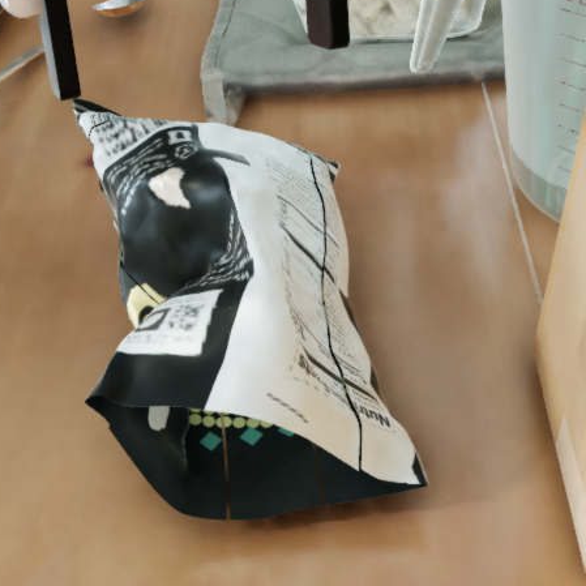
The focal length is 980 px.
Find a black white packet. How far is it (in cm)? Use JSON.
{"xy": [234, 230], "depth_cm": 31.3}
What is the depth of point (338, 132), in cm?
47.7
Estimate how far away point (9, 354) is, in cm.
39.1
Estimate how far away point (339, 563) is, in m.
0.295
